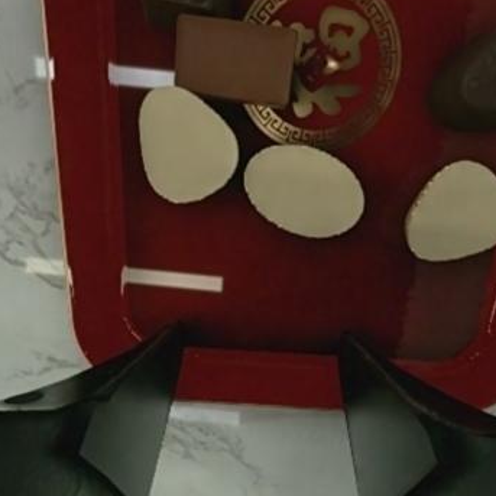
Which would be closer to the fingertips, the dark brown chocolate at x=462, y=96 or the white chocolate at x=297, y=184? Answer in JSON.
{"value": "white chocolate"}
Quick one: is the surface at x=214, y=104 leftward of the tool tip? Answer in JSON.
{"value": true}
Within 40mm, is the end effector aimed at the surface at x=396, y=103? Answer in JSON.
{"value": false}
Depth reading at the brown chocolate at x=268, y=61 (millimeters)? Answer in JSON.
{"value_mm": 116}
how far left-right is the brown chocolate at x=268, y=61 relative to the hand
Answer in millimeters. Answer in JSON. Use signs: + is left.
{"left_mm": -1}
